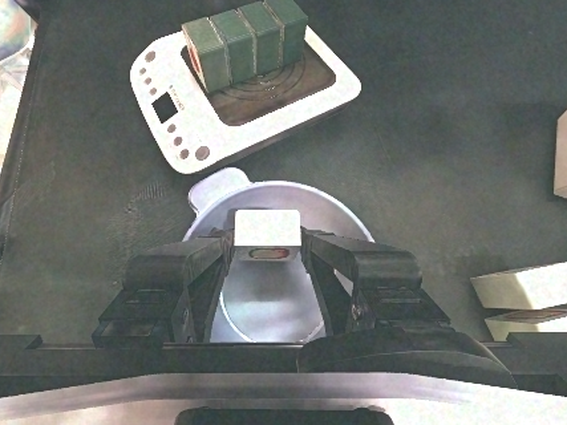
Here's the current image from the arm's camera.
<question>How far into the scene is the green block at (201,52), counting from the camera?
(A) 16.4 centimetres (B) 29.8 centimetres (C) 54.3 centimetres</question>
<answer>A</answer>
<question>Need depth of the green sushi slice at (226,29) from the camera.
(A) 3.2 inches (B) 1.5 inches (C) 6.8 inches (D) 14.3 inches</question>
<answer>C</answer>
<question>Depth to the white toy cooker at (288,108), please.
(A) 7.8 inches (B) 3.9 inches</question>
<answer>A</answer>
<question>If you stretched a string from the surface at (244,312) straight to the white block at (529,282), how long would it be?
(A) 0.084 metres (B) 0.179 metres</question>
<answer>B</answer>
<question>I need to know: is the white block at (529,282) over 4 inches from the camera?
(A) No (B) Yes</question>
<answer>B</answer>
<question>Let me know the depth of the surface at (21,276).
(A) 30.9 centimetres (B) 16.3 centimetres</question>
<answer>B</answer>
